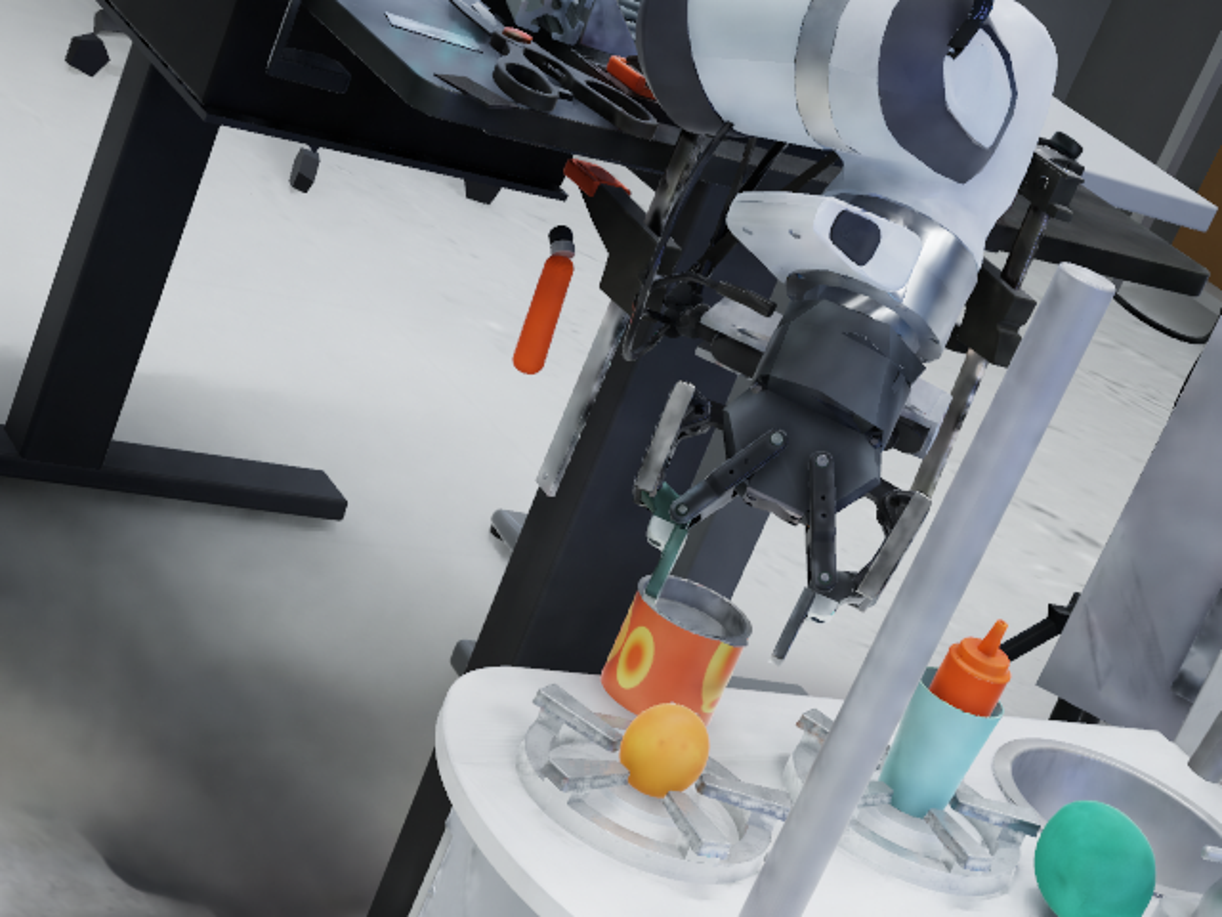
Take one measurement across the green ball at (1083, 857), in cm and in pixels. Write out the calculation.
Actual size: about 6.2 cm
Edges: (1033, 857), (1155, 857)
Size in pixels = 1155 - 1033 = 122 px
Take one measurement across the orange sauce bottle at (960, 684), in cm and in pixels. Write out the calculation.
Actual size: about 3.4 cm
Edges: (937, 672), (996, 702)
Size in pixels = sqrt((996 - 937)^2 + (702 - 672)^2) = 66 px
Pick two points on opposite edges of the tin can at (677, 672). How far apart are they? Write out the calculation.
Actual size: about 6.3 cm
Edges: (615, 644), (723, 693)
Size in pixels = sqrt((723 - 615)^2 + (693 - 644)^2) = 119 px
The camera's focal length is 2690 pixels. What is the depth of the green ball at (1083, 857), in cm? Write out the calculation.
Depth = focal length * actual size / size in pixels = 2690 * 6.2 / 122 = 136.7 cm
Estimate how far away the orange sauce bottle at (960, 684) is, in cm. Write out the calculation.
Depth = focal length * actual size / size in pixels = 2690 * 3.4 / 66 = 138.6 cm
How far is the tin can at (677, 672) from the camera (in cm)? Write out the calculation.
Depth = focal length * actual size / size in pixels = 2690 * 6.3 / 119 = 142.4 cm
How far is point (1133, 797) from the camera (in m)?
1.600
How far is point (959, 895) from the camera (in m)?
1.365
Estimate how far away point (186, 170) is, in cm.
236.5
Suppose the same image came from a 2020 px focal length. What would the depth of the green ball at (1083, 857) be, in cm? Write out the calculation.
Depth = focal length * actual size / size in pixels = 2020 * 6.2 / 122 = 102.7 cm
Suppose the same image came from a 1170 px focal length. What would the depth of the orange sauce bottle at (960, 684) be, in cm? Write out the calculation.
Depth = focal length * actual size / size in pixels = 1170 * 3.4 / 66 = 60.3 cm
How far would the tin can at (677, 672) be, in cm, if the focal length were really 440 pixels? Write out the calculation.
Depth = focal length * actual size / size in pixels = 440 * 6.3 / 119 = 23.3 cm
